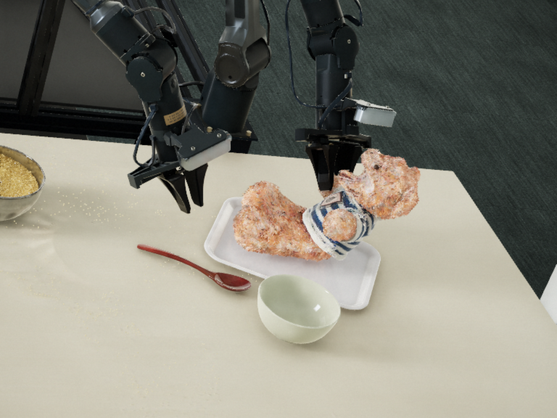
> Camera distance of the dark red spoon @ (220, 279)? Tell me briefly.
Roughly 2.33 metres from the viewpoint.
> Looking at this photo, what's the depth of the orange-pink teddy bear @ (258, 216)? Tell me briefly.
It's 2.38 metres away.
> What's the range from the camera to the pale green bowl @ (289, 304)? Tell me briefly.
Close to 2.32 metres.
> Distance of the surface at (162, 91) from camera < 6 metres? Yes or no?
Yes.
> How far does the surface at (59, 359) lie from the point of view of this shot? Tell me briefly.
It's about 2.09 metres away.
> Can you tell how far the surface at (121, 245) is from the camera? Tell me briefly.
Somewhere near 2.34 metres.
